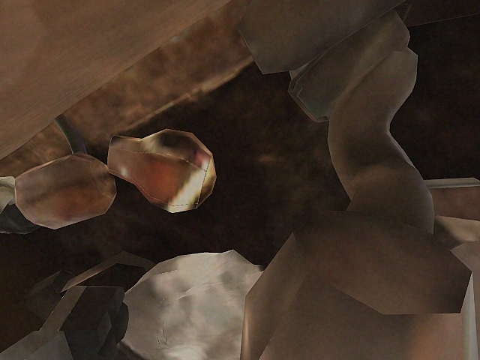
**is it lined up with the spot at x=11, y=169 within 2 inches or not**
no

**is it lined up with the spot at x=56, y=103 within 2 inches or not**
no

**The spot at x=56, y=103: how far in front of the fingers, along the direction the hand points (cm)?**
3.9 centimetres

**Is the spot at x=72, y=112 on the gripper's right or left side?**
left

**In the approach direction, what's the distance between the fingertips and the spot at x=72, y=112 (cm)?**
7.3 centimetres

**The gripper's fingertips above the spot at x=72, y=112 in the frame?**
no

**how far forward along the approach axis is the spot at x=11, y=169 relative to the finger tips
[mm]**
109 millimetres

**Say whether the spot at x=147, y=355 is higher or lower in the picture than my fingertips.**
lower

